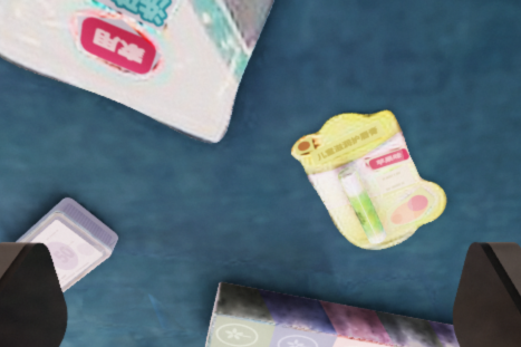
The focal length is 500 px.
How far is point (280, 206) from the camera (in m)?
0.42
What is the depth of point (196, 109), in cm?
36.0
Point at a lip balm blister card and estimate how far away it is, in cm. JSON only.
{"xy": [366, 212], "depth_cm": 40.1}
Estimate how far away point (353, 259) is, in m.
0.45
